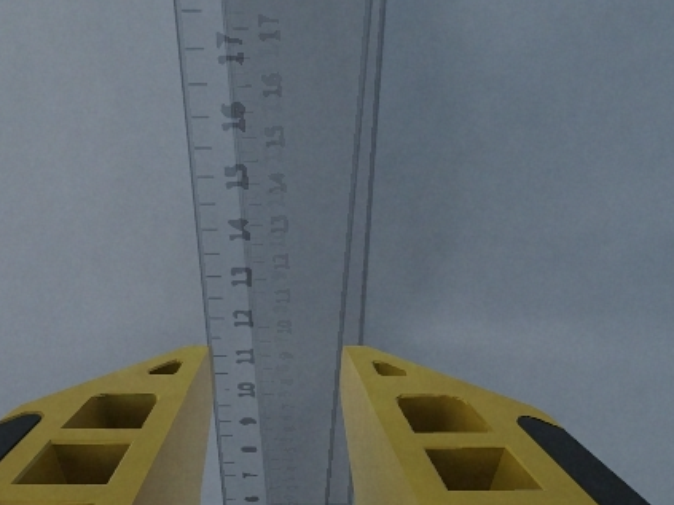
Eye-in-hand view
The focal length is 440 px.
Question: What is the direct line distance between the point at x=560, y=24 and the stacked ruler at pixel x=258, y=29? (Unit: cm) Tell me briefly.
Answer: Looks like 5.6cm.

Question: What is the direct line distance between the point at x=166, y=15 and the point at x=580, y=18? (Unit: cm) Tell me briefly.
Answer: Looks like 7.3cm.

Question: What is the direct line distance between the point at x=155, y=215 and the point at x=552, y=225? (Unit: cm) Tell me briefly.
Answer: Looks like 8.9cm.

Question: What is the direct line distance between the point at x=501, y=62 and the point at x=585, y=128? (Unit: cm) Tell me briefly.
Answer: Looks like 2.3cm.

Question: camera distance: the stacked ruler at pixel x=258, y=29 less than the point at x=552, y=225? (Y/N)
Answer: Y

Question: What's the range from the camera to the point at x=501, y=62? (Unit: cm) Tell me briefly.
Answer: I'd estimate 8.3cm.

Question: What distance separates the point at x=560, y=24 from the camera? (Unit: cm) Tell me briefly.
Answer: Roughly 8.0cm from the viewpoint.

